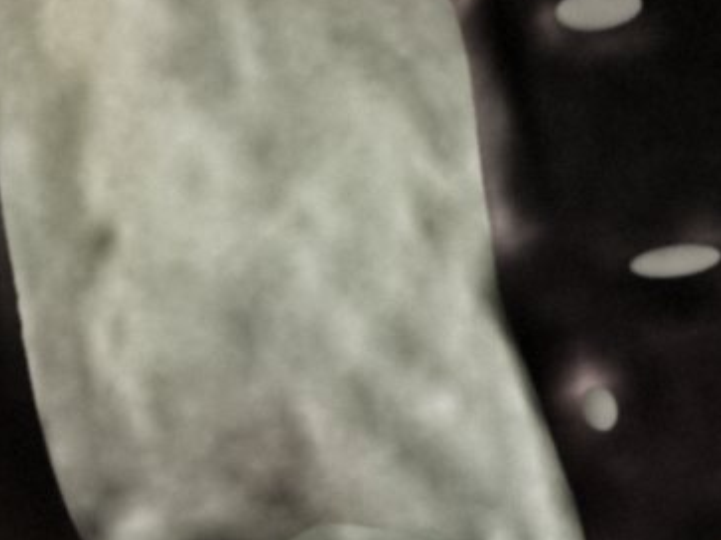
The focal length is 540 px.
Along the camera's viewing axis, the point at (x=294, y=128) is 2.4 inches out.
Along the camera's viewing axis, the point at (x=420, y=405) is 2.4 inches out.
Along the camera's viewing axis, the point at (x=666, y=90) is 2.6 inches out.
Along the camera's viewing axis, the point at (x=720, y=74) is 2.6 inches out.
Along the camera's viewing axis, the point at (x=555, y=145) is 2.6 inches out.
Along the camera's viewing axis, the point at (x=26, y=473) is 2.4 inches out.
